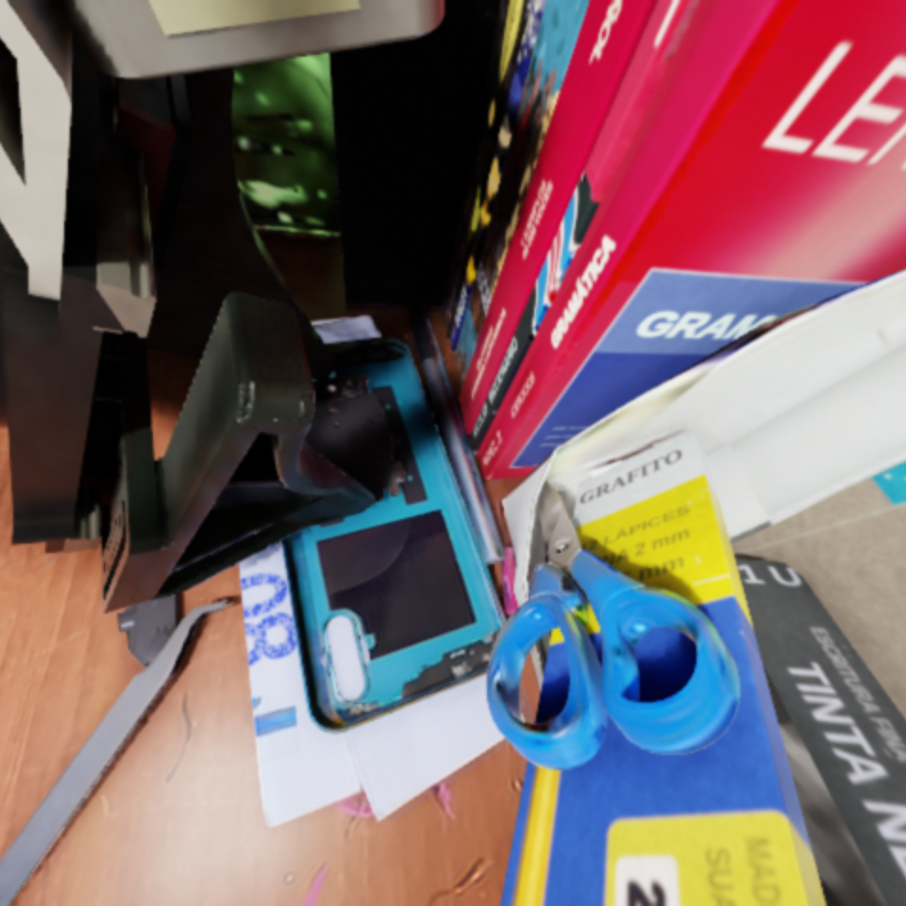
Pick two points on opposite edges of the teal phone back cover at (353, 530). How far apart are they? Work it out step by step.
Physical size ≈ 7.7 cm
Edges: (283, 556), (460, 493)
Size in pixels = √((460 - 283)² + (556 - 493)²) = 188 px
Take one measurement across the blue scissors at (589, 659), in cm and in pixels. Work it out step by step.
Physical size ≈ 4.5 cm
Edges: (515, 748), (651, 587)
Size in pixels = √((651 - 515)² + (748 - 587)²) = 211 px
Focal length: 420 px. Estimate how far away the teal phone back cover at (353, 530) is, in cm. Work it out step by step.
Distance from the camera = focal length · physical size / size in pixels = 420 · 7.7 / 188 = 17.2 cm
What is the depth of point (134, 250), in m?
0.063
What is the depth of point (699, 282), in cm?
10.0
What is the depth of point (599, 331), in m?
0.112
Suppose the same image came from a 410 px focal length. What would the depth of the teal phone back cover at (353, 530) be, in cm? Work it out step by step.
Distance from the camera = focal length · physical size / size in pixels = 410 · 7.7 / 188 = 16.8 cm
